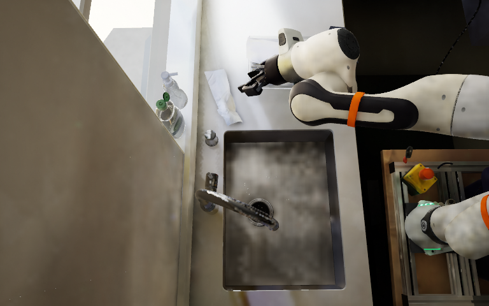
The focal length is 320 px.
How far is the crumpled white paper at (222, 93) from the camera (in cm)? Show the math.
Physical size ~ 22.2 cm
Endpoints: (214, 70), (232, 123)
Size in the image = sqrt((232 - 214)**2 + (123 - 70)**2) = 56 px
Depth = focal length * physical size / size in the image = 320 * 22.2 / 56 = 126.9 cm
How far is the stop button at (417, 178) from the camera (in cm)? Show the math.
Physical size ~ 9.1 cm
Endpoints: (409, 169), (427, 189)
Size in the image = sqrt((427 - 409)**2 + (189 - 169)**2) = 27 px
Depth = focal length * physical size / size in the image = 320 * 9.1 / 27 = 107.9 cm
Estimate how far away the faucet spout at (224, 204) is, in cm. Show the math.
Physical size ~ 22.5 cm
Endpoints: (194, 194), (278, 223)
Size in the image = sqrt((278 - 194)**2 + (223 - 194)**2) = 89 px
Depth = focal length * physical size / size in the image = 320 * 22.5 / 89 = 80.9 cm
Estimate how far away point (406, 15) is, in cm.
233.7
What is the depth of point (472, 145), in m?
2.073
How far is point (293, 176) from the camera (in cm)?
132.5
